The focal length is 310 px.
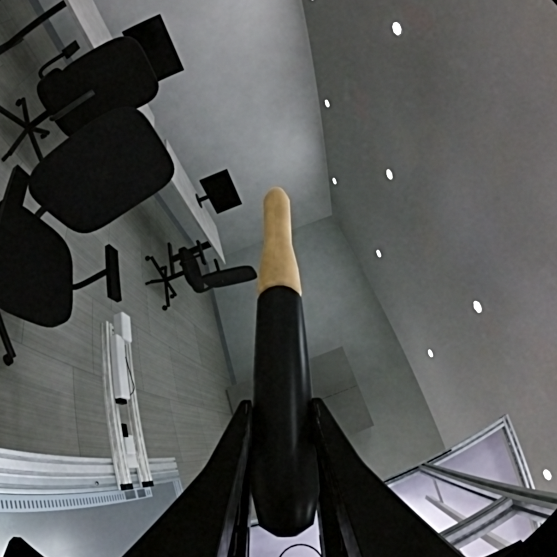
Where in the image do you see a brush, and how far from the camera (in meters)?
(293, 447), 0.078 meters

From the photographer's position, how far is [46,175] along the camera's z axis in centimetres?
86.7

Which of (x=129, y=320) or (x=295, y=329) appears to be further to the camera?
(x=129, y=320)

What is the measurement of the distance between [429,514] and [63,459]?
1059 mm

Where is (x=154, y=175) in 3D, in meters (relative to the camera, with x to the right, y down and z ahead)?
(-0.520, -0.433, 1.162)

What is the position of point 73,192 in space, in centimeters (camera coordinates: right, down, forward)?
(-81.8, -34.4, 99.7)

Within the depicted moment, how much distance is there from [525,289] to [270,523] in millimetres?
2001

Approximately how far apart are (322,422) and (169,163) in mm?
1281

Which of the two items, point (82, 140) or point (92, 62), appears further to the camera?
point (92, 62)

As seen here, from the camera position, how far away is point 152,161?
3.612ft

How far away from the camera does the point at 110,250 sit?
4.004 feet

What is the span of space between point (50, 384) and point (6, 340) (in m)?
0.401

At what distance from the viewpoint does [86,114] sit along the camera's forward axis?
4.529ft

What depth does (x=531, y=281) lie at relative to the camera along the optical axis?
134.0 cm

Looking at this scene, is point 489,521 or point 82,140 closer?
point 489,521

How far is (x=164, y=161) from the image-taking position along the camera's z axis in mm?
1132

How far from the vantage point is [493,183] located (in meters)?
1.410

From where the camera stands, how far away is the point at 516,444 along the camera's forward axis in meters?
0.708
